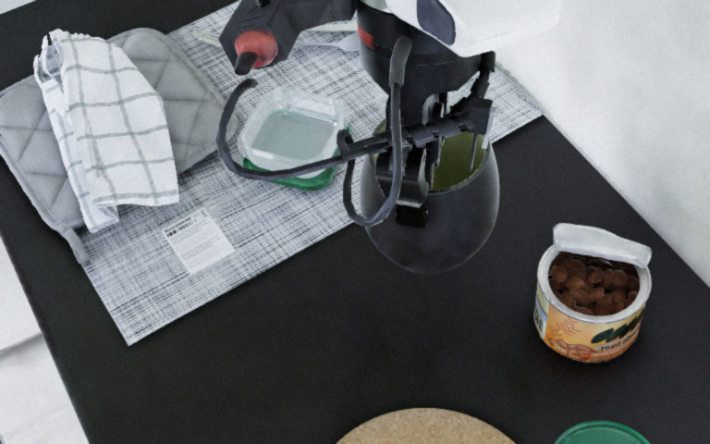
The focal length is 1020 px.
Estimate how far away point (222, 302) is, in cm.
87.6
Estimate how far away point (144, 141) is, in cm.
95.1
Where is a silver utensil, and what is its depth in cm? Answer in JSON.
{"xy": [349, 43], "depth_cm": 105.5}
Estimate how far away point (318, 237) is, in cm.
90.8
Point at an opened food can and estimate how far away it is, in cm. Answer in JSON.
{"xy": [567, 332], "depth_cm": 78.9}
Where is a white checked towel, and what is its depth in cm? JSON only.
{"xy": [108, 167], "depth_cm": 91.5}
